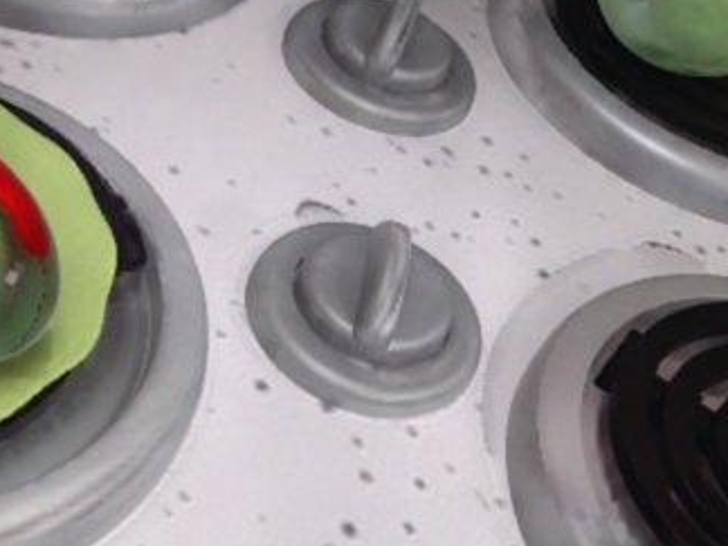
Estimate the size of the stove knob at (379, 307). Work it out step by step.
True size ≈ 3.5 cm
Opposite edges: (329, 236), (419, 363)
Size in pixels = √((419 − 329)² + (363 − 236)²) = 156 px
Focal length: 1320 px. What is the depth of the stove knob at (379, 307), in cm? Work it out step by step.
Distance from the camera = focal length × true size / size in pixels = 1320 × 3.5 / 156 = 29.6 cm
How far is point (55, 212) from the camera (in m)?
0.26
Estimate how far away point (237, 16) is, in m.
0.36
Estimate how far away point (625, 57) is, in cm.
37.6
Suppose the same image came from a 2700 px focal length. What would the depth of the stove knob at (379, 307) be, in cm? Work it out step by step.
Distance from the camera = focal length × true size / size in pixels = 2700 × 3.5 / 156 = 60.6 cm
